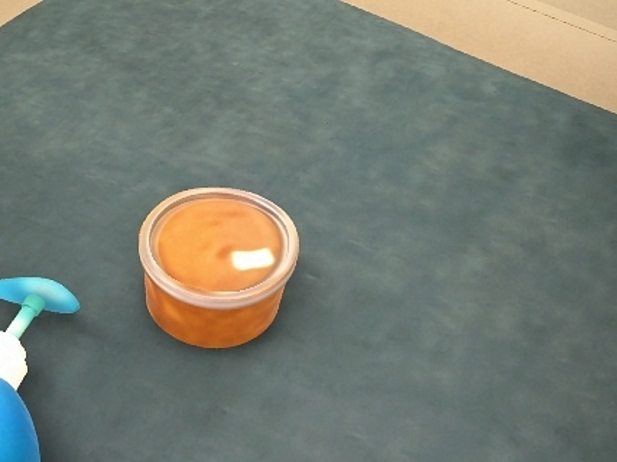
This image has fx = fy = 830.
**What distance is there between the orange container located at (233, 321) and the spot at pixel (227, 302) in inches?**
1.0

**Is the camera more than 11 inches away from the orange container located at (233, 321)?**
yes

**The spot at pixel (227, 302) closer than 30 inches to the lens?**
yes

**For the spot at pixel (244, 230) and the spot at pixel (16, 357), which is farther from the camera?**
spot at pixel (244, 230)

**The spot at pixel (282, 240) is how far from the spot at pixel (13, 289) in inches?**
6.2

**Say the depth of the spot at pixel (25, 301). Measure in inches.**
18.4

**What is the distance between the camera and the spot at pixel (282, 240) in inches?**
19.6

